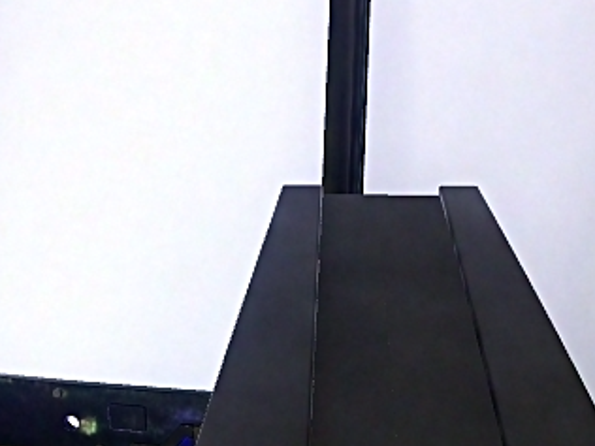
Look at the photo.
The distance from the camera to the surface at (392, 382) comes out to 5.3 cm.
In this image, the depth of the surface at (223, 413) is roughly 4.9 cm.
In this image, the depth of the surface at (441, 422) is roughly 4.9 cm.
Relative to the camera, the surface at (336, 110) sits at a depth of 11.7 cm.
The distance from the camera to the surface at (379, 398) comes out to 5.2 cm.
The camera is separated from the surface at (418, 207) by 7.7 cm.
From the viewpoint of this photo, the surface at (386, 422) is 4.9 cm away.
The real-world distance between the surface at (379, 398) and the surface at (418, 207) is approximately 3.1 cm.
